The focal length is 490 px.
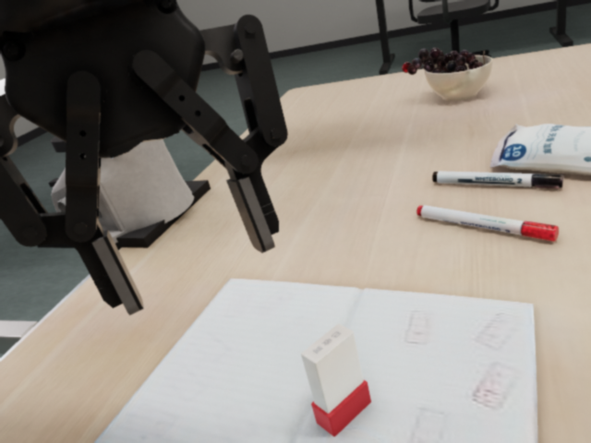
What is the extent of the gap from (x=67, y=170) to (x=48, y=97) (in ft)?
0.10

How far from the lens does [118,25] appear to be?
20.2 cm

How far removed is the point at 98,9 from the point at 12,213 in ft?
0.29

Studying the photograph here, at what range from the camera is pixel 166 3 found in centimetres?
20.9

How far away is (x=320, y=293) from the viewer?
461mm

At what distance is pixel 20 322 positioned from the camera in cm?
60.9

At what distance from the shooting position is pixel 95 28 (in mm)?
199

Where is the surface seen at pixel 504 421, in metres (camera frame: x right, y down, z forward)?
(0.131, 0.125, 0.307)

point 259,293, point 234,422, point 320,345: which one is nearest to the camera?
point 320,345

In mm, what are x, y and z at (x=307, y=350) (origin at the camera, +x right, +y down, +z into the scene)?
(8, 80, 306)

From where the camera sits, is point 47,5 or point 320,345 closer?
point 47,5

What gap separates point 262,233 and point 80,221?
3.13 inches

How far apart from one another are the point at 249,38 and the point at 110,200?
472 millimetres

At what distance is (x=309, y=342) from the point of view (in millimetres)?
405

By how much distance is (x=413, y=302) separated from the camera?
42.3 cm

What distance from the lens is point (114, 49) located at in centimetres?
20.3

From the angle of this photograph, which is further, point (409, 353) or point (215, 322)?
point (215, 322)
